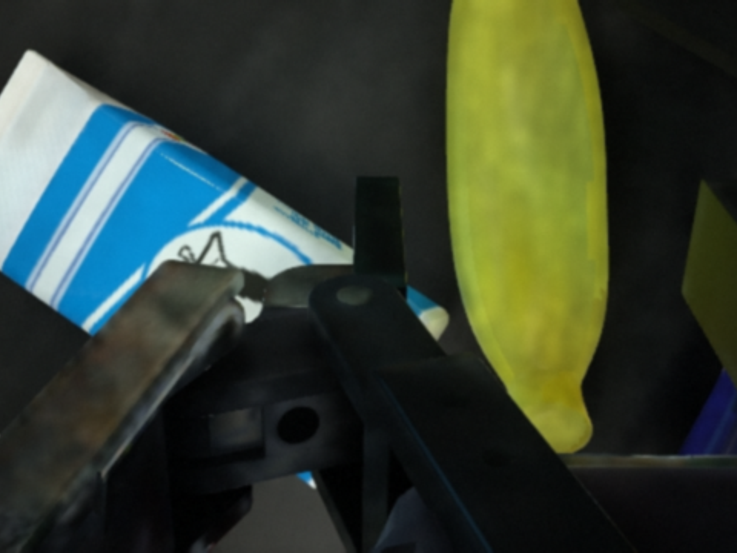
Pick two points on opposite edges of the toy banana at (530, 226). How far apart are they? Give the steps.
Physical span ~ 3.1 cm
Edges: (450, 226), (607, 226)
Apparent span = 607 - 450 = 157 px
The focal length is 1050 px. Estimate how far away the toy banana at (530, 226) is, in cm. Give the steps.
Depth = focal length * physical span / apparent span = 1050 * 3.1 / 157 = 20.7 cm
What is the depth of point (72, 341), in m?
0.246
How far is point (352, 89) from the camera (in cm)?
23.4
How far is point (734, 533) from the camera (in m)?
0.091
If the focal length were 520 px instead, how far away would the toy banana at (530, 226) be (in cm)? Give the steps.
Depth = focal length * physical span / apparent span = 520 * 3.1 / 157 = 10.3 cm
